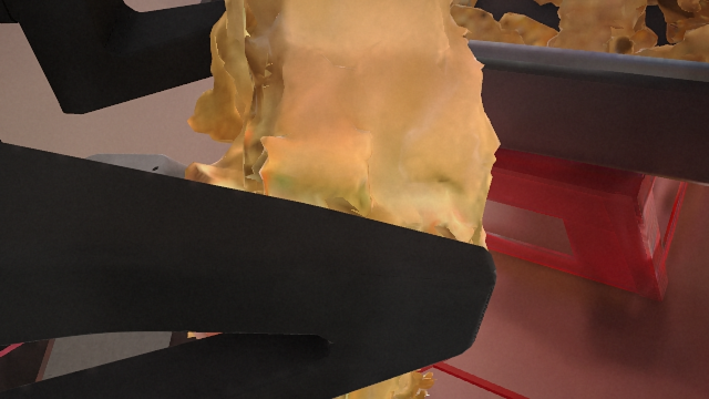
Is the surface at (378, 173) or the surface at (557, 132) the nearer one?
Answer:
The surface at (378, 173)
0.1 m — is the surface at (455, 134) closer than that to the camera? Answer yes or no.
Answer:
Yes
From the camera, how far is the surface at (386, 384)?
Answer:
0.072 m
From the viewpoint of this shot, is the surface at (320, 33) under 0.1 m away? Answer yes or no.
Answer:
Yes
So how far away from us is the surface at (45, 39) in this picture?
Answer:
0.113 m
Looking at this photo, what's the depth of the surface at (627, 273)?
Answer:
0.828 m
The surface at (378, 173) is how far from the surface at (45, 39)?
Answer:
0.083 m
